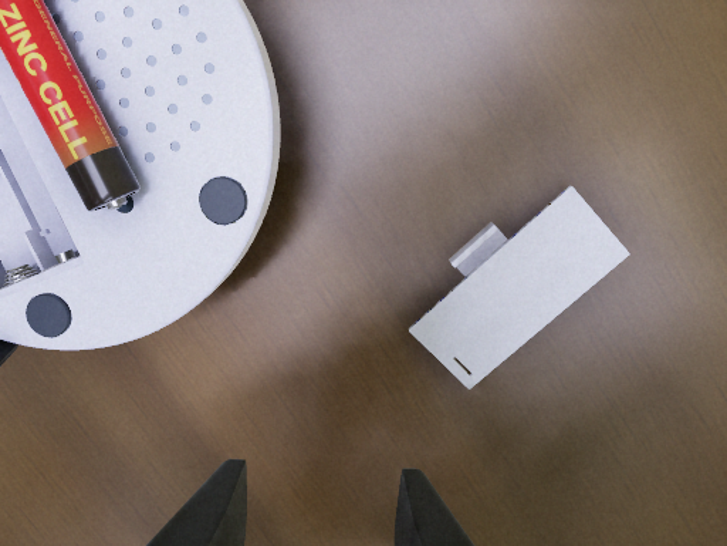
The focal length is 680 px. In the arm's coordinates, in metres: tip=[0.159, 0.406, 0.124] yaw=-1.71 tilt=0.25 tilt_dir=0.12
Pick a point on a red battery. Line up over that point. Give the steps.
Red battery: pixel (70, 131)
Spot straight below the gripper: (351, 342)
Gap right in the image ≈ -0.049 m
Gap up in the image ≈ 0.053 m
Image right, in the arm's axes = (cos(yaw), sin(yaw)) = (cos(-1.71), sin(-1.71)) = (-0.139, -0.990)
Image up, in the arm's axes = (-sin(yaw), cos(yaw)) = (0.990, -0.139)
Move = gap right × image right + gap up × image up = -0.049 × (-0.139, -0.990) + 0.053 × (0.990, -0.139) = (0.059, 0.041) m
Goal = tip + move = (0.159, 0.406) + (0.059, 0.041) = (0.218, 0.447) m
Distance to move = √(0.059² + 0.041²) = 0.072 m
Lined up to begin with (within 0.02 m)? 0.072 ≥ 0.02, so no
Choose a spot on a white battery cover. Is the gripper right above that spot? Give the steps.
White battery cover: pixel (565, 239)
Spot straight below the gripper: (351, 342)
Gap right in the image ≈ 0.051 m
Gap up in the image ≈ 0.032 m
Image right, in the arm's axes = (cos(yaw), sin(yaw)) = (cos(-1.71), sin(-1.71)) = (-0.139, -0.990)
Image up, in the arm's axes = (-sin(yaw), cos(yaw)) = (0.990, -0.139)
Move = gap right × image right + gap up × image up = 0.051 × (-0.139, -0.990) + 0.032 × (0.990, -0.139) = (0.025, -0.055) m
Goal = tip + move = (0.159, 0.406) + (0.025, -0.055) = (0.184, 0.351) m
Distance to move = √(0.025² + (-0.055)²) = 0.060 m
Lined up (within 0.02 m)? 0.060 ≥ 0.02, so no
